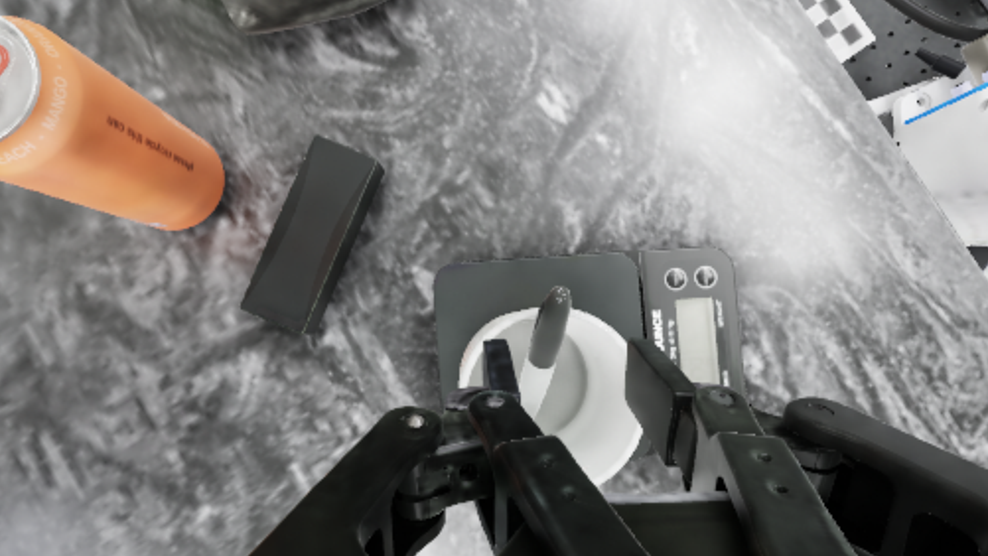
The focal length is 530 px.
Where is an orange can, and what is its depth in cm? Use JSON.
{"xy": [4, 75], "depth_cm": 20.5}
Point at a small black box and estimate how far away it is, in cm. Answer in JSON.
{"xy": [334, 202], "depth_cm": 32.9}
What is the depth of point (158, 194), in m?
0.289
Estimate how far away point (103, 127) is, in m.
0.231
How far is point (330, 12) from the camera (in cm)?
33.8
